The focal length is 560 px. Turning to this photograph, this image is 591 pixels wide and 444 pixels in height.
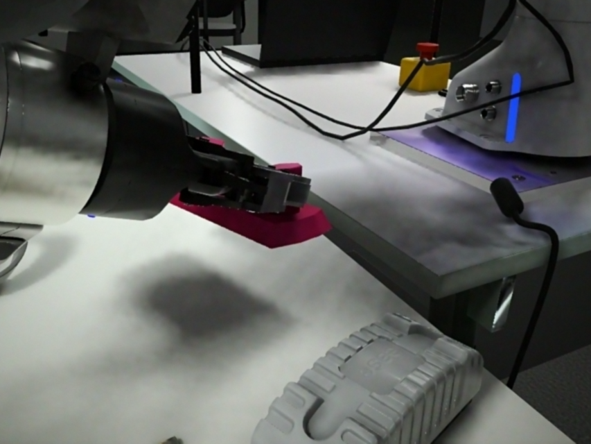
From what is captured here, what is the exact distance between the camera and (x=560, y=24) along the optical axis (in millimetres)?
594

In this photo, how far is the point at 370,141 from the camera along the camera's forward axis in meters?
0.77

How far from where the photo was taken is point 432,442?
311 mm

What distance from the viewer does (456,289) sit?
0.46m

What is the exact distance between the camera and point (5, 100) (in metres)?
0.22

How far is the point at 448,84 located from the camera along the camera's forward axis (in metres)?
1.16

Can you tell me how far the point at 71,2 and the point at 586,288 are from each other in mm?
2045

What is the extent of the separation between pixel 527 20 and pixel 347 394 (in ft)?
1.68

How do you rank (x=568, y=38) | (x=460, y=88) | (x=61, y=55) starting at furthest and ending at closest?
(x=460, y=88), (x=568, y=38), (x=61, y=55)

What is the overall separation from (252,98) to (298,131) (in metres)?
0.22

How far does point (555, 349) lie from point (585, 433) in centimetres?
31.9

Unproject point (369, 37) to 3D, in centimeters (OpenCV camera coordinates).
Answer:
(17.6, -43.6, 133.3)

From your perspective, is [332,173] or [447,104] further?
[447,104]

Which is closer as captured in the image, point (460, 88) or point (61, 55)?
point (61, 55)

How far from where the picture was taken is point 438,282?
448 millimetres

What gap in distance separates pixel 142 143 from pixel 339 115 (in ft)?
2.12

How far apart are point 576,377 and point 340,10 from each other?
1111 mm

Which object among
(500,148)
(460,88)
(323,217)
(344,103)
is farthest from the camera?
(344,103)

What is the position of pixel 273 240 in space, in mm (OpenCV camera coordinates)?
(-16, 13, 394)

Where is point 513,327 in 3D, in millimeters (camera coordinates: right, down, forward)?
(649, 314, 1681)

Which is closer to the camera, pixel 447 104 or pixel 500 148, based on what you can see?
pixel 500 148

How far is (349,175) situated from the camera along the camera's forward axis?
648mm

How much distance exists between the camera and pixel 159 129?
289mm
